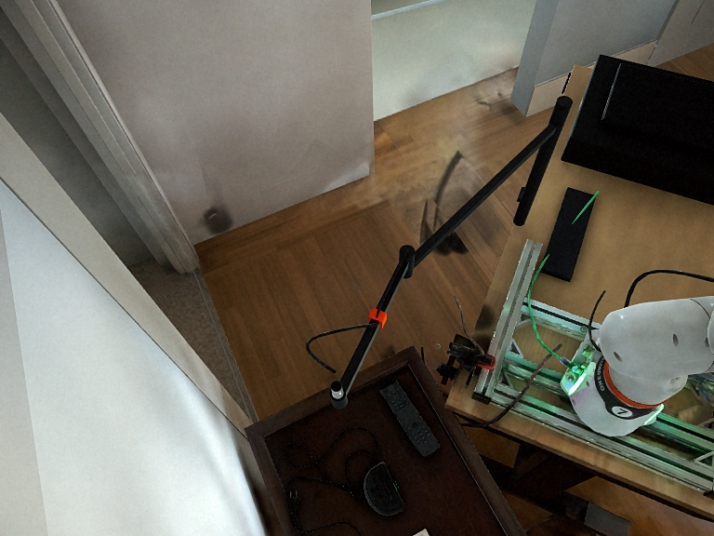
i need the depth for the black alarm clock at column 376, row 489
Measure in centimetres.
106 cm.
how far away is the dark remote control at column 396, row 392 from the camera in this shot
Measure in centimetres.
119 cm.
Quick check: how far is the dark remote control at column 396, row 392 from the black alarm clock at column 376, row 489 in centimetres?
21 cm.
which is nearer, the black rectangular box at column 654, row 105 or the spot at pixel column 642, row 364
The spot at pixel column 642, row 364.
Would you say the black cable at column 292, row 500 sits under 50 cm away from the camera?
No.
